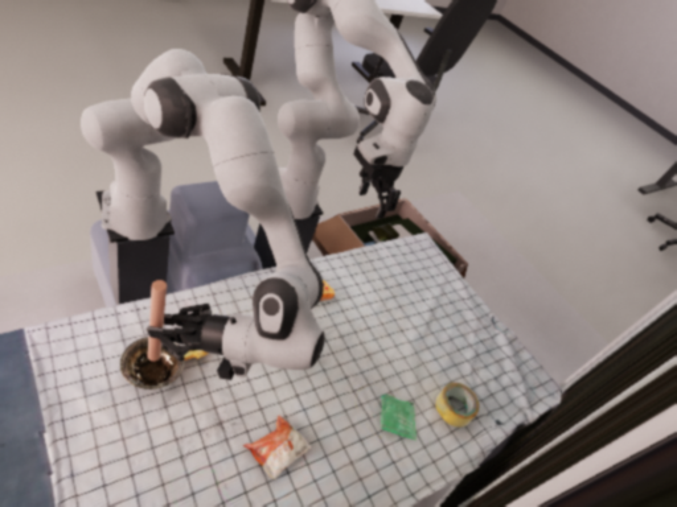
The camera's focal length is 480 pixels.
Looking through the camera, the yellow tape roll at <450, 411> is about 1184 mm away.
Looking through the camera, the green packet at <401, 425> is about 1152 mm away.
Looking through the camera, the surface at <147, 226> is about 1306 mm away.
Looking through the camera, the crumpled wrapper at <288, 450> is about 1016 mm away.
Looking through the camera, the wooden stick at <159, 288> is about 867 mm away.
